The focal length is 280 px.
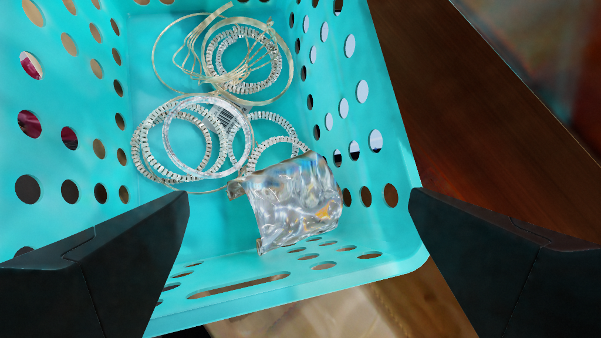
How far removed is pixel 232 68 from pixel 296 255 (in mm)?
194

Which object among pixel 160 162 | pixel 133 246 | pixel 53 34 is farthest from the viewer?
pixel 160 162

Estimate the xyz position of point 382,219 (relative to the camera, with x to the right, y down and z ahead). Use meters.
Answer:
(0.052, 0.032, 0.179)

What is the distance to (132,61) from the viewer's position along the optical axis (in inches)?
10.39

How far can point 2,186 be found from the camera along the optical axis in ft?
0.414

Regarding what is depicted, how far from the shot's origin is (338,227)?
23.6 centimetres

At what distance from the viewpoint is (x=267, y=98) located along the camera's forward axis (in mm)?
277

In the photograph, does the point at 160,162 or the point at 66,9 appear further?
the point at 160,162

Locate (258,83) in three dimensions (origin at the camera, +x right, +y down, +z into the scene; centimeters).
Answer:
(-4.0, -8.2, 26.6)

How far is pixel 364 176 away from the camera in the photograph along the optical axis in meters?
0.193

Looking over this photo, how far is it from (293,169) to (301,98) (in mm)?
106

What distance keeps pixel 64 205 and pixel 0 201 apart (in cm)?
3.5

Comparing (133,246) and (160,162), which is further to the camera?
(160,162)

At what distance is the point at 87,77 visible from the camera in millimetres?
200

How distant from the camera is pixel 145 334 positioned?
0.115 metres

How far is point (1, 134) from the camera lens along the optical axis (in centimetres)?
13.0

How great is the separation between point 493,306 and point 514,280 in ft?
0.037

